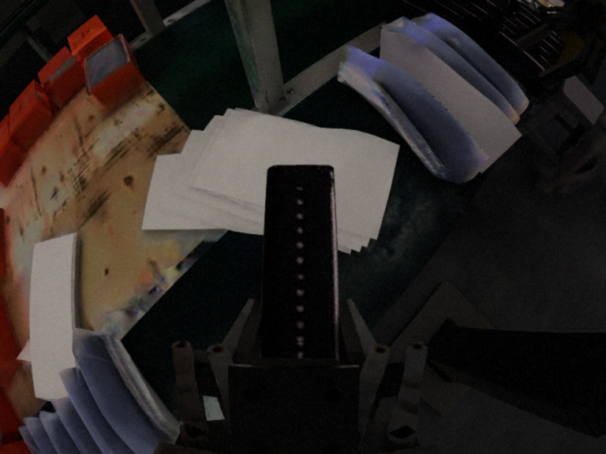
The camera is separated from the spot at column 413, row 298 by 104.9 centimetres.
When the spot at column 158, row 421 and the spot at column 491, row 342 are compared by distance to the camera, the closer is the spot at column 158, row 421.
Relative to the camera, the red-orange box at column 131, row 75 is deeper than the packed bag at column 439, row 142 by 11.2 centimetres.
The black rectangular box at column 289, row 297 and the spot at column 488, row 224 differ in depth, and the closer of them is the black rectangular box at column 289, row 297.
